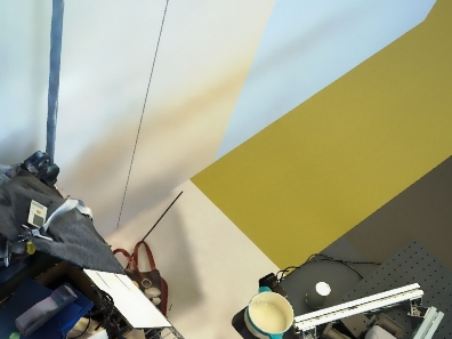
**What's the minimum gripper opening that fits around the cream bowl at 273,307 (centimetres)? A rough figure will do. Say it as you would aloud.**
Thirteen centimetres.

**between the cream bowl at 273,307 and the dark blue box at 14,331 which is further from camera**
The cream bowl.

